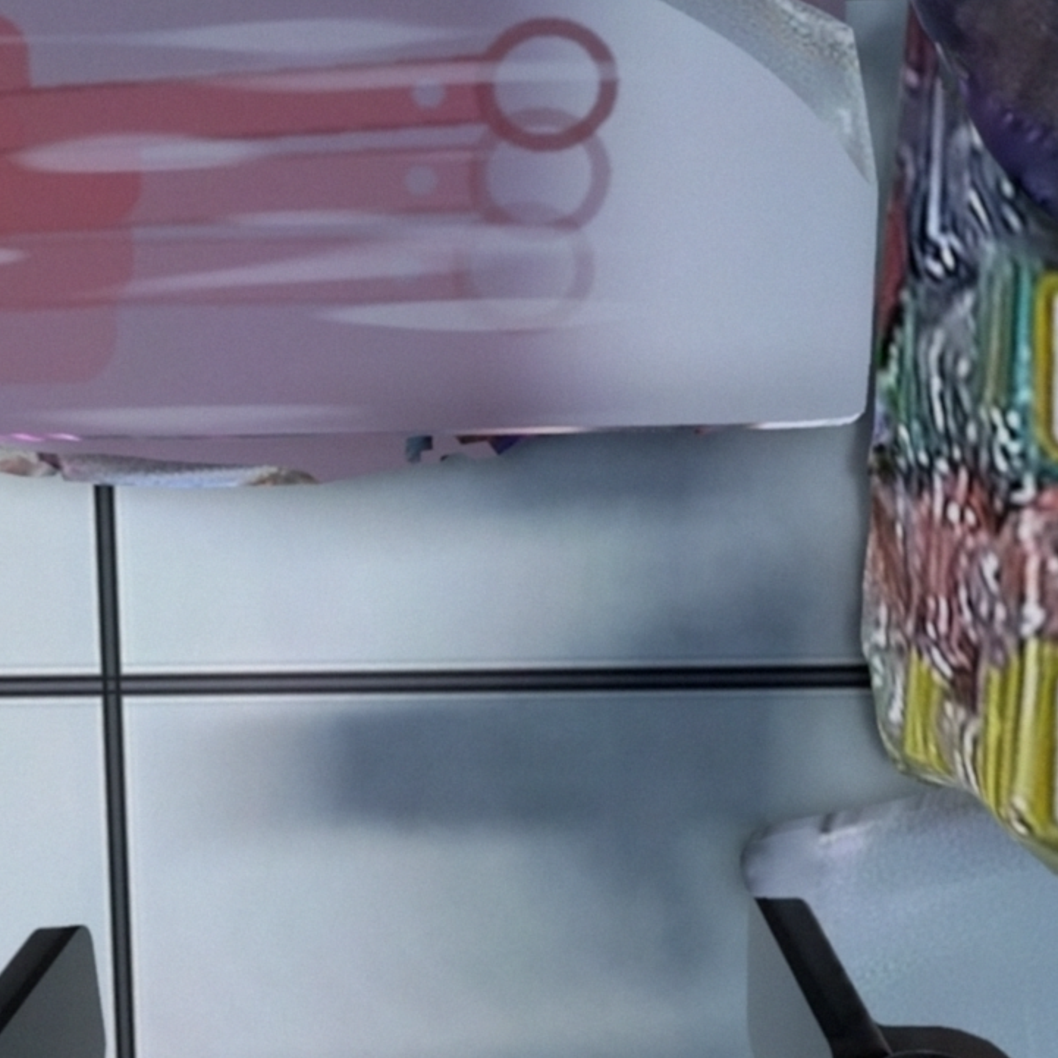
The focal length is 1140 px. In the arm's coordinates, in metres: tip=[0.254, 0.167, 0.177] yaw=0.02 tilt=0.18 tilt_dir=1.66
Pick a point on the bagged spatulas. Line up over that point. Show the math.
Bagged spatulas: pixel (204, 197)
Going straight down, the gripper lands at: (465, 771)
Offset right in the image ≈ -0.054 m
Offset up in the image ≈ 0.146 m
Image right, in the arm's axes = (cos(yaw), sin(yaw)) = (cos(0.02), sin(0.02)) = (1.000, 0.020)
Image up, in the arm's axes = (-sin(yaw), cos(yaw)) = (-0.020, 1.000)
Move = offset right × image right + offset up × image up = -0.054 × (1.000, 0.020) + 0.146 × (-0.020, 1.000) = (-0.057, 0.145) m
Target = tip + move = (0.254, 0.167) + (-0.057, 0.145) = (0.197, 0.312) m
Length of the move = √((-0.057)² + 0.145²) = 0.156 m
Lined up before the move (within 0.02 m)? 0.156 ≥ 0.02, so no
